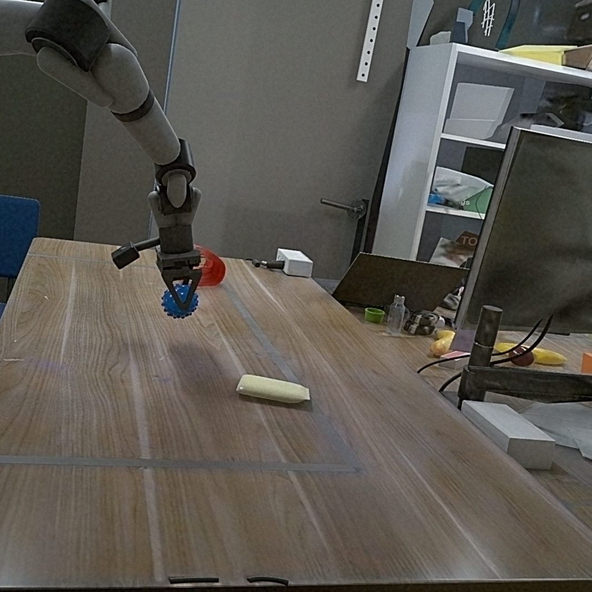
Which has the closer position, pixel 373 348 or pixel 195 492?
pixel 195 492

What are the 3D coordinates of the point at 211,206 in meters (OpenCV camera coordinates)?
(-0.359, -0.380, 3.205)

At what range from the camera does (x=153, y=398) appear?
1074mm

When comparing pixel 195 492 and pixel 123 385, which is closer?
pixel 195 492

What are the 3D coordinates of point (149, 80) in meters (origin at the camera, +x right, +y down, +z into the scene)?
(-0.587, -0.865, 3.002)

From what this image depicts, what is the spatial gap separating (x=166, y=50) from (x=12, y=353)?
2.126 m

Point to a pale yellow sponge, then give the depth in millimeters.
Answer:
[288,391], 1135 millimeters

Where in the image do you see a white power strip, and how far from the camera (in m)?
(297, 269), 2.033 m

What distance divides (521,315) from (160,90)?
81.10 inches

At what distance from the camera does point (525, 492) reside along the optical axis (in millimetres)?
978

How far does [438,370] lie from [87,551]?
987mm

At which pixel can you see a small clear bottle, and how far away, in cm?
(397, 305), 174.3 cm

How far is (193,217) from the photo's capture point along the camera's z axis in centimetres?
125.4

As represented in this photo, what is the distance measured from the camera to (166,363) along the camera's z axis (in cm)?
122.2

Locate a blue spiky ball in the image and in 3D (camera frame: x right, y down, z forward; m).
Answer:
(177, 313), at (-0.203, 0.029, 1.294)

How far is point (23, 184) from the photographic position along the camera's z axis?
3023mm

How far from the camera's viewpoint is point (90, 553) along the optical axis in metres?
0.699

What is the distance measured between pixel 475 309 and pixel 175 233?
564 mm

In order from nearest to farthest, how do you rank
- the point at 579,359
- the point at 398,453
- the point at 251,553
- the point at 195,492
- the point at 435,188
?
the point at 251,553 → the point at 195,492 → the point at 398,453 → the point at 579,359 → the point at 435,188

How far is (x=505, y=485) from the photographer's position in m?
0.988

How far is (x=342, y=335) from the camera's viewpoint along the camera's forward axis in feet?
5.087
